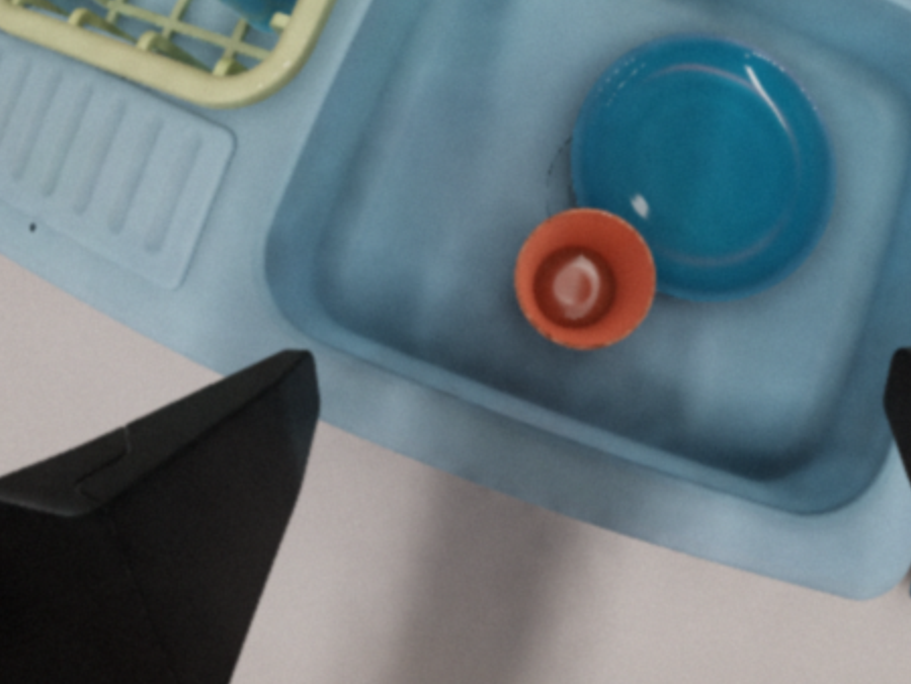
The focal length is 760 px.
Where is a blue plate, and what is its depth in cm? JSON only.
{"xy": [737, 215], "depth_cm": 26.9}
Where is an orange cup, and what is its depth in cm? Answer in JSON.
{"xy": [575, 274], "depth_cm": 26.8}
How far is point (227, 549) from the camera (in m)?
0.078
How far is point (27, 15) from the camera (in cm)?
21.6
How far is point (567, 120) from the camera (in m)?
0.279
